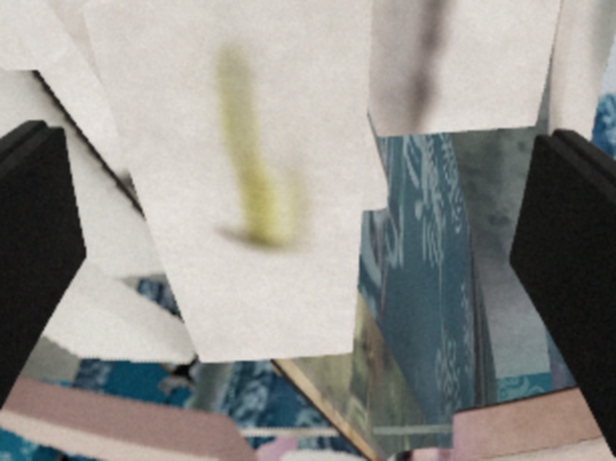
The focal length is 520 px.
How much distance separates the camera from the surface at (332, 187)?
1: 9.1 centimetres 2: 17.5 centimetres 3: 65.1 centimetres 4: 33.7 centimetres
1
Does the surface at (31, 139) lie farther from the camera than the surface at (123, 199)?
1: Yes 2: No
2
Please tell me the depth of the surface at (119, 95) as seen from the camera.
1: 8.0 centimetres 2: 11.5 centimetres
1
Along the viewing direction, how far away is the surface at (293, 163)?
1: 8.7 centimetres 2: 4.4 centimetres 3: 6.2 centimetres
1
Camera distance of the surface at (79, 243)?
1: 7.6 centimetres 2: 32.0 centimetres 3: 15.6 centimetres 4: 3.7 centimetres
1
